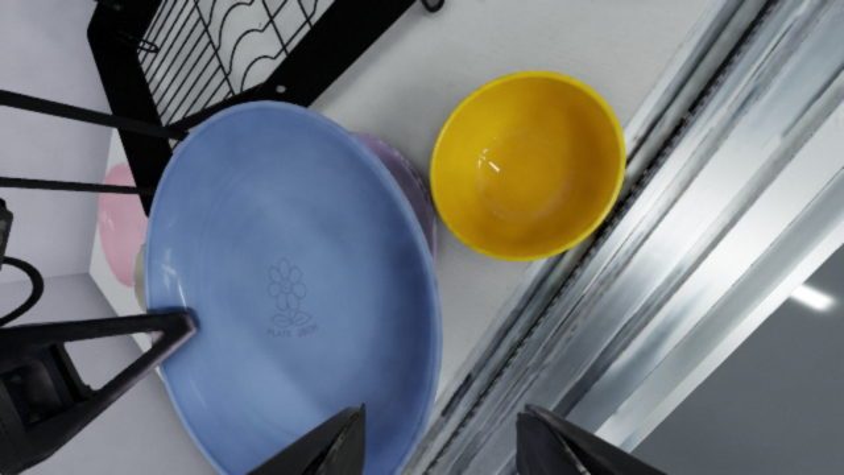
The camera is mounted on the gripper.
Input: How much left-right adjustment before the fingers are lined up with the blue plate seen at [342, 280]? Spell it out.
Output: Four centimetres to the left.
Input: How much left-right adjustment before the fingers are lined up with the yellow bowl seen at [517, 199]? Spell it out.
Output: Seven centimetres to the right.
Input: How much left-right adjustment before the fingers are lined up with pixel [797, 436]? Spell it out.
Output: Twenty-two centimetres to the right.
